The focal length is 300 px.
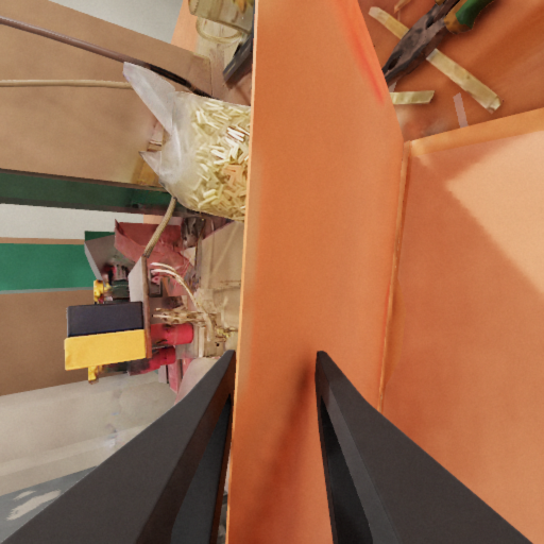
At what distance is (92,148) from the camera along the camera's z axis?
21.56 inches

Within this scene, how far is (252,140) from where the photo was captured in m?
0.062

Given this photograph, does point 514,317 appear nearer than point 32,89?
Yes

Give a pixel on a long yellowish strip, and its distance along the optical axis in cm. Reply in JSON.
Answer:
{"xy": [475, 91], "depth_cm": 22.4}

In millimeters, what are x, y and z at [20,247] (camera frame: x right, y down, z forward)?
(-435, -43, 518)

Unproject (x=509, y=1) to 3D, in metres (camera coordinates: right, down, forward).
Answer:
(0.163, -0.186, 0.206)

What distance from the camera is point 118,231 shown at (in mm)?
497

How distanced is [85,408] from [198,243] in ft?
4.333

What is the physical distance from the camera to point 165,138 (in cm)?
33.8

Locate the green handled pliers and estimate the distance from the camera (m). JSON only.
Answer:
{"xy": [456, 22], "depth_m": 0.221}

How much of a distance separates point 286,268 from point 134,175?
23.35 inches

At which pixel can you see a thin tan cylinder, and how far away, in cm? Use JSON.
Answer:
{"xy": [87, 82], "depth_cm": 38.3}

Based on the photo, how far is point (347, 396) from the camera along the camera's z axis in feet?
0.246

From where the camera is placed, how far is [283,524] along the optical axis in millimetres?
108

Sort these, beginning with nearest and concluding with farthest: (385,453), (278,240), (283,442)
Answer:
(385,453), (278,240), (283,442)

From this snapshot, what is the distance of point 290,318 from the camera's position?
9.1cm

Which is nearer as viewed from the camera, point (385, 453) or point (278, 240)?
point (385, 453)

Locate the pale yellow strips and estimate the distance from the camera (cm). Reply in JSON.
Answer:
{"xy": [405, 98], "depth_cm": 27.0}

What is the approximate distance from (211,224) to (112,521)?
700mm

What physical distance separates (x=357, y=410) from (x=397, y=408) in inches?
9.73

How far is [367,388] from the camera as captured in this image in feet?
0.753
